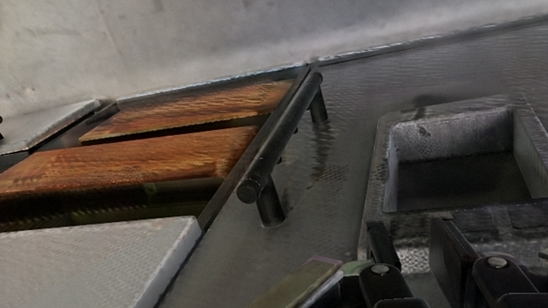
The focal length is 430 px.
i need the depth for the surface at (160, 238)
A rough figure will do. Maybe 27 cm.
i need the depth for the surface at (209, 282)
A rough figure will do. Maybe 24 cm.
Gripper-to-surface at (209, 282) alignment offset, please. A rough figure will do. Slide 9 cm left and 5 cm down.
Is the surface at (160, 238) right of the gripper or left of it? Left for the surface at (160, 238).
